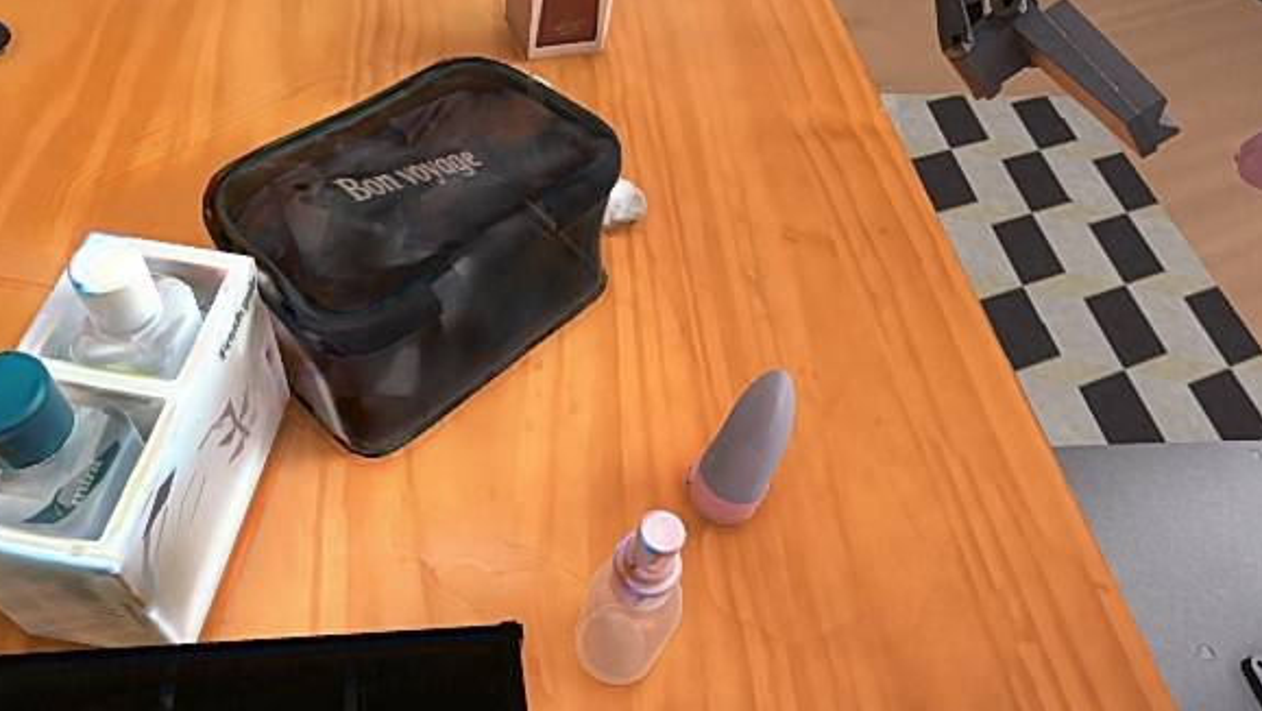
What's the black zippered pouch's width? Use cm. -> 17.0 centimetres
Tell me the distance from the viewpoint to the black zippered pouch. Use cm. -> 34.2 centimetres
